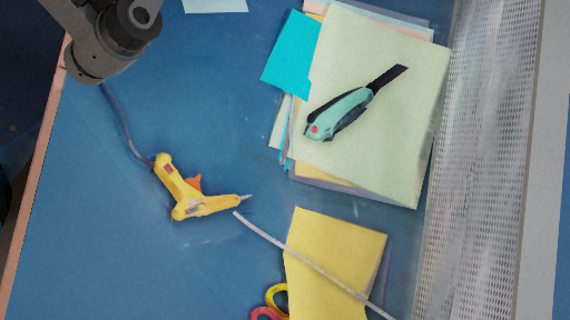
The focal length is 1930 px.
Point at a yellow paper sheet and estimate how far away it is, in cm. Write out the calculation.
Position in the image: (338, 258)
Edges: (287, 237), (378, 267)
Size in pixels = sqrt((378 - 287)^2 + (267 - 237)^2) = 96 px
Actual size ≈ 14.4 cm
Distance from the camera = focal length * actual size / size in pixels = 1930 * 14.4 / 96 = 289.5 cm
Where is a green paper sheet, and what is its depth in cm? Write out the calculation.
Position in the image: (411, 102)
Edges: (310, 89), (436, 123)
Size in pixels = sqrt((436 - 310)^2 + (123 - 89)^2) = 131 px
Actual size ≈ 20.5 cm
Distance from the camera = focal length * actual size / size in pixels = 1930 * 20.5 / 131 = 302.0 cm
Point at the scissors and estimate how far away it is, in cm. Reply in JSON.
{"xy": [274, 313], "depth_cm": 273.2}
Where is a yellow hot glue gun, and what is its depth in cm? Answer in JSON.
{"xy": [187, 197], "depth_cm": 275.7}
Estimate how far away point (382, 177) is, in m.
2.909
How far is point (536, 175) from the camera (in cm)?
253.9
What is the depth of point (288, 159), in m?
2.875
